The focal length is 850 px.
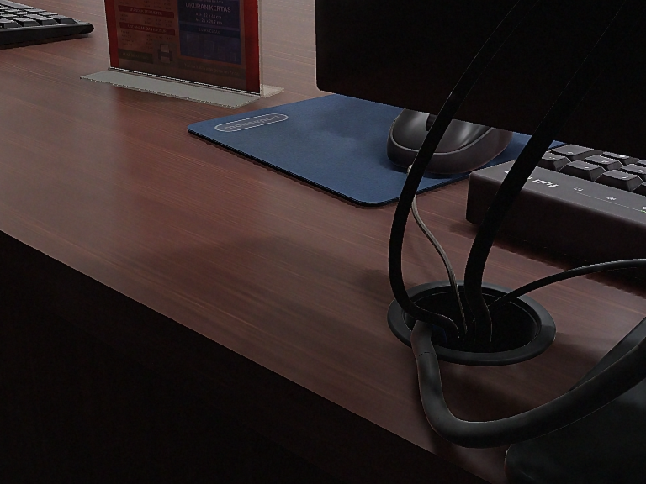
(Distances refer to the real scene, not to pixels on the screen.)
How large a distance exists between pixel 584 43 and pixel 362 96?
11.7 cm

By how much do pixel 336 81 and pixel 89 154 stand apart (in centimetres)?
21.0

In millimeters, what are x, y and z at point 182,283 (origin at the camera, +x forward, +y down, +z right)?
(355, 17, -59)

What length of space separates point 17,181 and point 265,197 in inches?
5.43

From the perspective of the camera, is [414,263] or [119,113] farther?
[119,113]

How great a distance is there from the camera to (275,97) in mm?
631

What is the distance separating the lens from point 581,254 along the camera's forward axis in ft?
1.22

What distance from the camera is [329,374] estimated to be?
29.4 centimetres

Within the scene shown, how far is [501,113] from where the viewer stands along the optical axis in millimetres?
307

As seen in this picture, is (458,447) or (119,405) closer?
(458,447)

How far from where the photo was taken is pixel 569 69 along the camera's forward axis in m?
0.27

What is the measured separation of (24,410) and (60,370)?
6.6cm

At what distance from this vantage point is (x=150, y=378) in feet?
1.24

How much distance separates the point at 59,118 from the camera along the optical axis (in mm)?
574

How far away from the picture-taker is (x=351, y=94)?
1.174 feet

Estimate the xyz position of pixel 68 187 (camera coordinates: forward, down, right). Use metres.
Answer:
(0.455, -0.029, -0.137)

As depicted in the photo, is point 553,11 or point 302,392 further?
point 302,392
